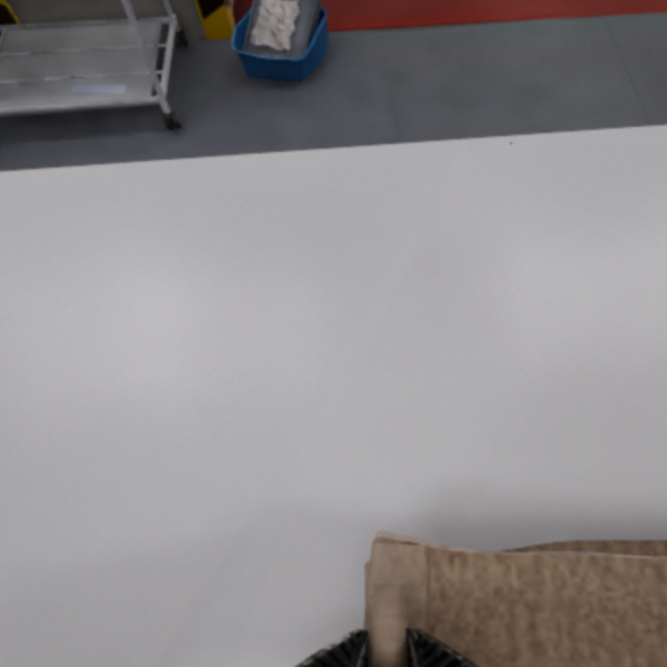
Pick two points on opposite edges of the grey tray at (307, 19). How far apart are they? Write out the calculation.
Real span ≈ 19.7 cm
Opposite edges: (250, 13), (315, 28)
Apparent span = √((315 − 250)² + (28 − 13)²) = 67 px
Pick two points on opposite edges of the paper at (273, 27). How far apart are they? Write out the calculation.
Real span ≈ 13.9 cm
Opposite edges: (269, 46), (280, 0)
Apparent span = √((280 − 269)² + (46 − 0)²) = 47 px
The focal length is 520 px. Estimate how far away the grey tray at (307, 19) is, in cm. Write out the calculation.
Distance = focal length × real span / apparent span = 520 × 19.7 / 67 = 152.9 cm
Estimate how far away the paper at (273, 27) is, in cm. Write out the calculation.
Distance = focal length × real span / apparent span = 520 × 13.9 / 47 = 153.8 cm
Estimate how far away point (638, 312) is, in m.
0.272
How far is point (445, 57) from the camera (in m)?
1.640
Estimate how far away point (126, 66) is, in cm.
148.7
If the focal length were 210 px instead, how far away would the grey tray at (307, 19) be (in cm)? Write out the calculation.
Distance = focal length × real span / apparent span = 210 × 19.7 / 67 = 61.7 cm
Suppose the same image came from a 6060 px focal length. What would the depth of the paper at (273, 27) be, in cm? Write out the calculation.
Distance = focal length × real span / apparent span = 6060 × 13.9 / 47 = 1792.2 cm
